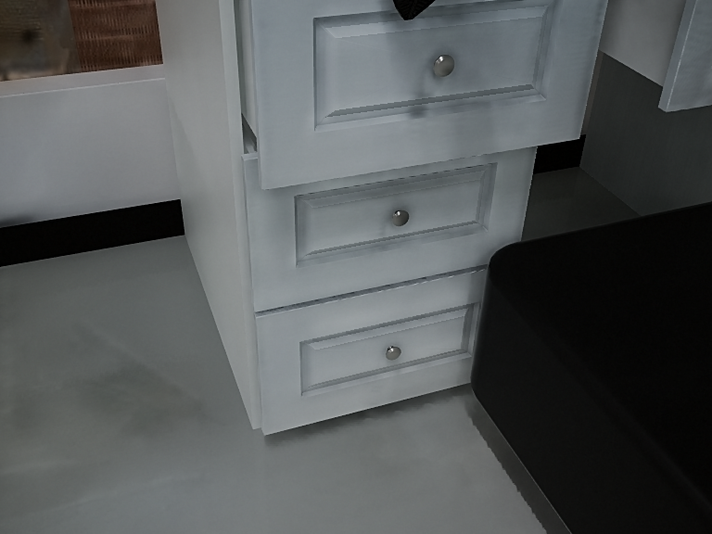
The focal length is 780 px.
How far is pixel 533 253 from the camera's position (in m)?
1.046

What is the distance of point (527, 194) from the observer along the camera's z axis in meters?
1.066

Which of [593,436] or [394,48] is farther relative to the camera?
[593,436]

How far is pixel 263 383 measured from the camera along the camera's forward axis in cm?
108.4

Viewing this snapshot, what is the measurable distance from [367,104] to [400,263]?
0.991ft

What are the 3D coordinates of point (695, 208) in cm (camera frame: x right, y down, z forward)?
(50.5, -8.7, 115.5)

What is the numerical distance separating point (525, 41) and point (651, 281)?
369mm

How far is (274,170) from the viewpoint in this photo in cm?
81.1

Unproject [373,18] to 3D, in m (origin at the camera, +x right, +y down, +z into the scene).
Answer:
(0.017, -0.244, 0.761)

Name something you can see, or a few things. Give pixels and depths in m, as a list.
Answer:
- white desk drawer (317, 342): 1.084 m

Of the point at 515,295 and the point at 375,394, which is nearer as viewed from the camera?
the point at 515,295

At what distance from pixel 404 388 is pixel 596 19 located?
60.5 cm

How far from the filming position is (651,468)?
774 millimetres

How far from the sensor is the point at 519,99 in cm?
87.6

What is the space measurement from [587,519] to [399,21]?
0.600m

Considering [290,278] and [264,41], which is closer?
[264,41]

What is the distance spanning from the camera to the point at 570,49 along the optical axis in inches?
33.77

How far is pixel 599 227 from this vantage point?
1104mm
